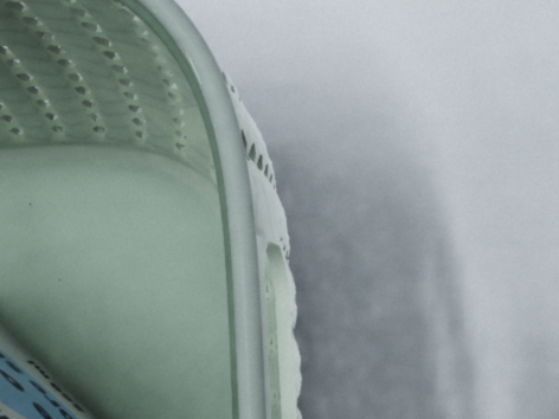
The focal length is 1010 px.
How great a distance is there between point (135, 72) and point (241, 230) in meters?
0.069

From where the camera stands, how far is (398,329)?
20.0cm

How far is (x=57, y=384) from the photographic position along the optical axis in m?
0.206

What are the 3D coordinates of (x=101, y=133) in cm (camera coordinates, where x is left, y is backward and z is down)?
(3.6, -20.4, -1.6)

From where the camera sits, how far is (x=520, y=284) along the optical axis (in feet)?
0.644

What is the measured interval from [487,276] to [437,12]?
0.179 feet

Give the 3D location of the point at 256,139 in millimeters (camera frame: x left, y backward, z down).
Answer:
(3, -130, -9)

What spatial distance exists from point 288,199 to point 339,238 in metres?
0.013

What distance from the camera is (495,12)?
20.4 centimetres

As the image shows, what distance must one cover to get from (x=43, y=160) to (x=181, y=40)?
0.350 ft

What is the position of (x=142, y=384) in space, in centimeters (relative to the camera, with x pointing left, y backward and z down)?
(2.8, -20.4, 3.6)

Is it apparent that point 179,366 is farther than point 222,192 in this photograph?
Yes

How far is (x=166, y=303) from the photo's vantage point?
205 millimetres

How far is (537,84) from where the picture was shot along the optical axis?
20.1cm

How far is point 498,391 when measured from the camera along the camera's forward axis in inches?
7.66

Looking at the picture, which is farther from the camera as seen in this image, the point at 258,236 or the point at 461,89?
the point at 461,89

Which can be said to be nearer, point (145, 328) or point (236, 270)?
point (236, 270)

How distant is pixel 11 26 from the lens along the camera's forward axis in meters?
0.159

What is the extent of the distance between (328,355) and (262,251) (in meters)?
0.092

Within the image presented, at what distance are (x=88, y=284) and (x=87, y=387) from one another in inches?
0.84

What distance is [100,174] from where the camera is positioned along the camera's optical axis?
0.212m
